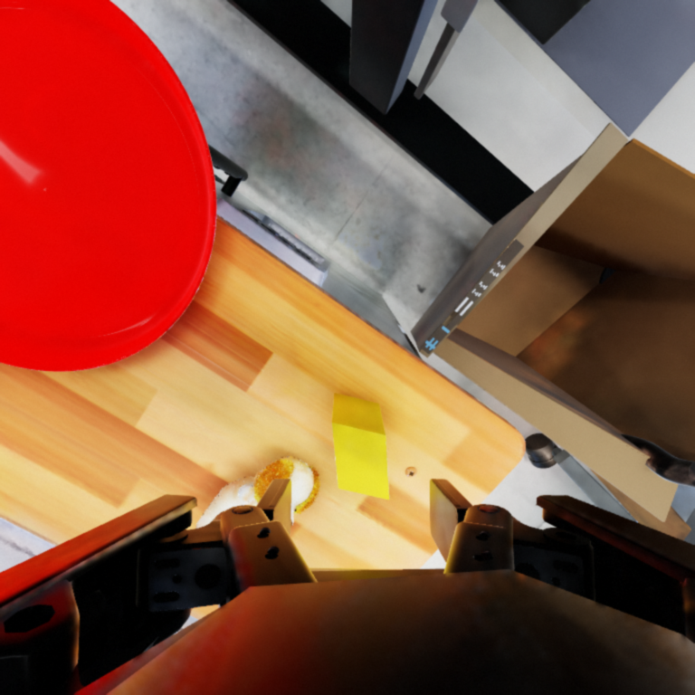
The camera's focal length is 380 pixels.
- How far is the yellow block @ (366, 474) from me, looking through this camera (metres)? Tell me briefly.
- The estimated depth of the yellow block @ (366, 474) from the camera is 0.201 meters.
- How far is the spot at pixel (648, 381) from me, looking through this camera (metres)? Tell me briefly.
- The estimated depth of the spot at pixel (648, 381) from the camera is 0.534 meters.
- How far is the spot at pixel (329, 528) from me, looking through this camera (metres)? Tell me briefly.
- The estimated depth of the spot at pixel (329, 528) from the camera is 0.258 meters.
